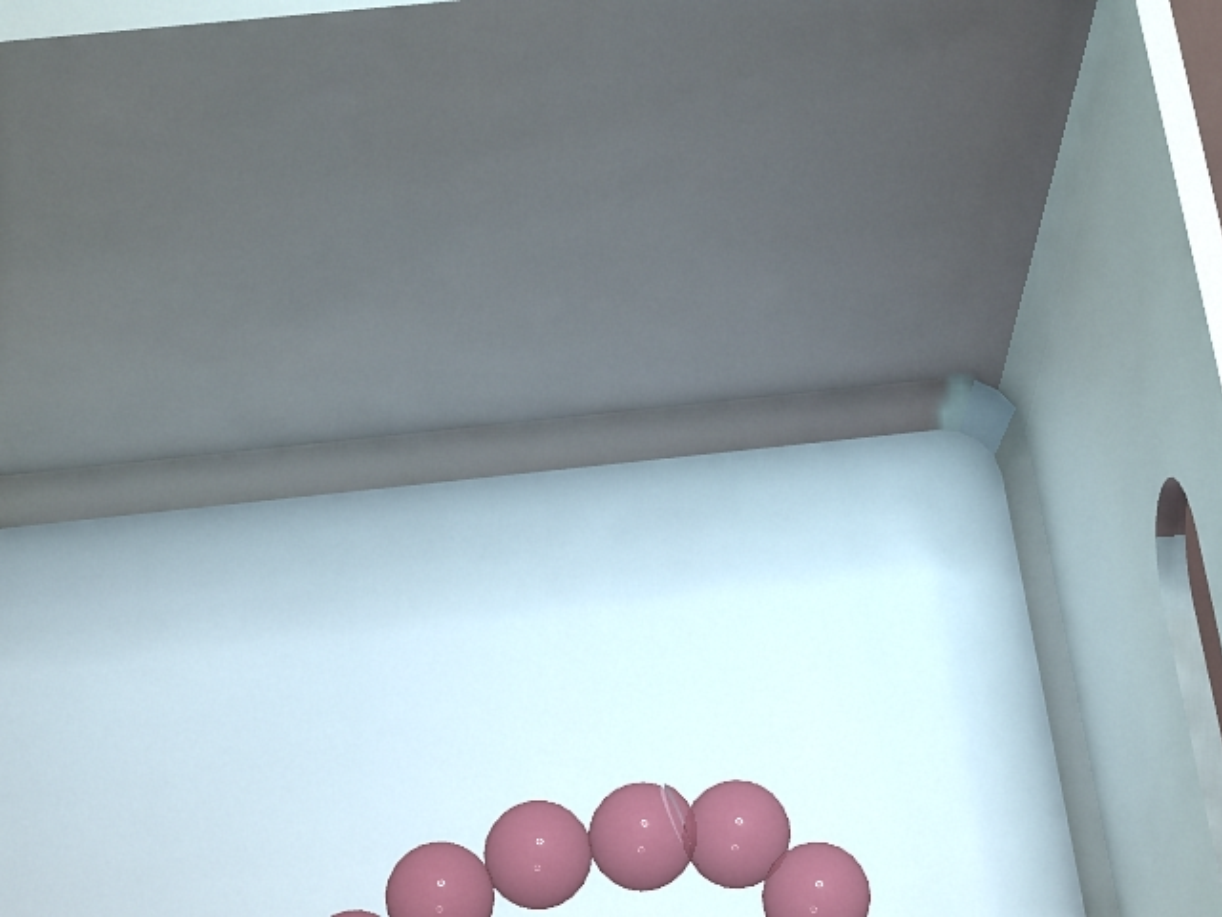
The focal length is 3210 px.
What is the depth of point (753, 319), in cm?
37.2
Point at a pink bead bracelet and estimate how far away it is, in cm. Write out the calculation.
Pixel: (539, 833)
Edge pixels: (412, 848), (843, 848)
Apparent span = 843 - 412 = 431 px
True span ~ 4.8 cm
Depth = focal length * true span / apparent span = 3210 * 4.8 / 431 = 35.7 cm
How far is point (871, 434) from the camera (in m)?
0.394
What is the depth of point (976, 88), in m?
0.335
